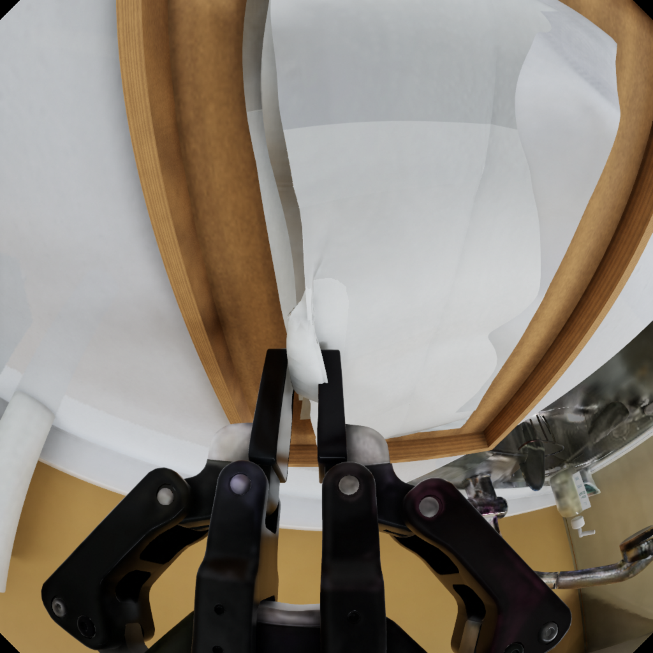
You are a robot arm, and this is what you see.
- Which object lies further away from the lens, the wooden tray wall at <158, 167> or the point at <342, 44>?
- Of the wooden tray wall at <158, 167> and the point at <342, 44>, the one with the larger depth is the wooden tray wall at <158, 167>.
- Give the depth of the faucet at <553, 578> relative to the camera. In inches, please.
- From the viewpoint of this photo, the faucet at <553, 578> is 10.0 in away.
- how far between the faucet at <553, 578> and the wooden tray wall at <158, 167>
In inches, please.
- The actual distance between the faucet at <553, 578> and the wooden tray wall at <158, 167> is close to 23.2 in.
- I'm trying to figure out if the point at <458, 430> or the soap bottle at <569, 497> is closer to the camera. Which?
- Comparing how far the point at <458, 430> and the soap bottle at <569, 497> are from the camera, the nearer is the point at <458, 430>.
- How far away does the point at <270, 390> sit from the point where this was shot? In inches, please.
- The distance from the camera to the point at <270, 390> comes out to 3.3 in.
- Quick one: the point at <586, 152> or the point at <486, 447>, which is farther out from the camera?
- Out of the point at <486, 447> and the point at <586, 152>, the one further from the camera is the point at <486, 447>.
